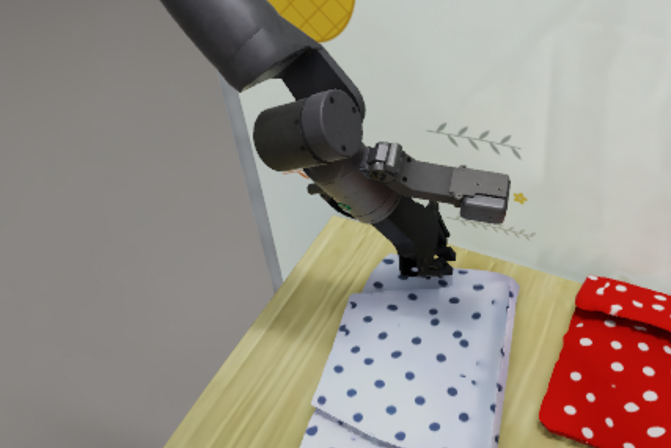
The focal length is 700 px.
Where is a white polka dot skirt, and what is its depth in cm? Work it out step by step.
Position in the image: (436, 360)
Edges: (328, 356), (505, 383)
Apparent span = √((505 - 328)² + (383 - 356)²) = 179 px
Real span ≈ 18.2 cm
Depth = focal length × real span / apparent span = 700 × 18.2 / 179 = 71.2 cm
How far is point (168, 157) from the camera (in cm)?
217.9
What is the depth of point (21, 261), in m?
1.87
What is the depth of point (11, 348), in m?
1.67
